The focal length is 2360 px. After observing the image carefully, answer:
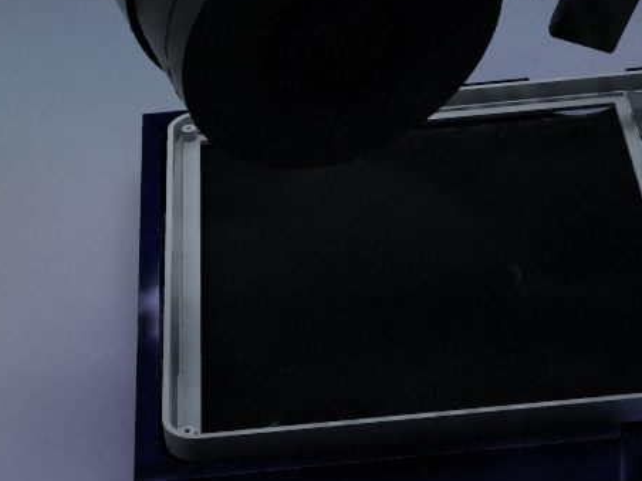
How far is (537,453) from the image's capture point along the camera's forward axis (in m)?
0.61

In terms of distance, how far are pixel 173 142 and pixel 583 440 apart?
0.20 metres

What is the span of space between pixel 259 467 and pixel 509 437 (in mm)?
65

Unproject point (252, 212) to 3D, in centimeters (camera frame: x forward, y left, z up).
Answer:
(72.5, 2.1, 0.9)

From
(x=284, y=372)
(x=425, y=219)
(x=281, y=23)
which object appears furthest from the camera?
(x=425, y=219)

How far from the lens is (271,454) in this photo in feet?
2.04

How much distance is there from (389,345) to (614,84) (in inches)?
5.79

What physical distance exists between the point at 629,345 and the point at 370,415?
0.08 m

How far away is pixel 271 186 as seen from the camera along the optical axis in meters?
0.74

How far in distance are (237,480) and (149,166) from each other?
0.16 meters

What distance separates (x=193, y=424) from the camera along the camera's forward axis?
63.3 cm

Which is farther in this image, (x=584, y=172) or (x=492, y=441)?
(x=584, y=172)

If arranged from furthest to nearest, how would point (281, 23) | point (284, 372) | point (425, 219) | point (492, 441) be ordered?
point (425, 219) > point (284, 372) > point (492, 441) > point (281, 23)

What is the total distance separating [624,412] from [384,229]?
0.394 ft

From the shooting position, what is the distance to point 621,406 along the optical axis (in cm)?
61.9

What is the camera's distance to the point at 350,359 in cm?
65.8

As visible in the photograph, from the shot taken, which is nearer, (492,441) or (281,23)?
(281,23)

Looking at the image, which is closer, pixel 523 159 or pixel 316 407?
pixel 316 407

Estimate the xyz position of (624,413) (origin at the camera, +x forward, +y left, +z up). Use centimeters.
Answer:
(62.0, -8.0, -4.6)

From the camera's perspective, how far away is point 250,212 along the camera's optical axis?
725 mm

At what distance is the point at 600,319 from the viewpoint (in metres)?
0.66

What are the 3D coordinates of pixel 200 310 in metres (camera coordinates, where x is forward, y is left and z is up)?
(0.684, 0.035, -0.020)

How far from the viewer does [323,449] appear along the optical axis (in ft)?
2.04
